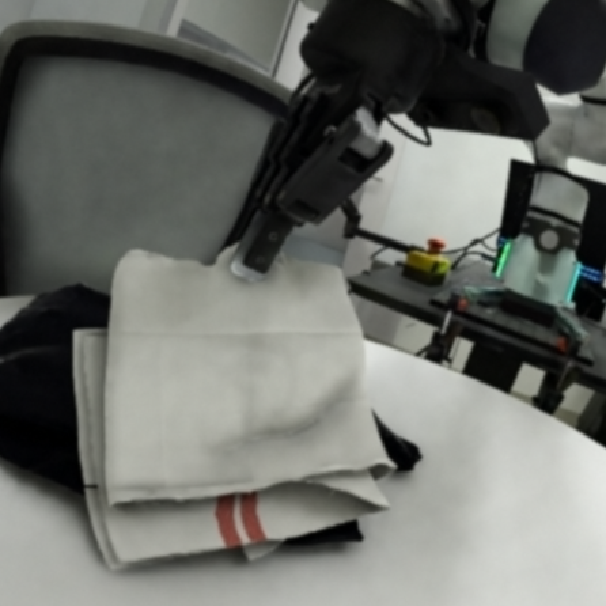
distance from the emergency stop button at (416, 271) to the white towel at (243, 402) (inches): 26.7
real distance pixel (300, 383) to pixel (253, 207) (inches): 4.2
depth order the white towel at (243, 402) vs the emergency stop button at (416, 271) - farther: emergency stop button
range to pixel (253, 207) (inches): 9.0
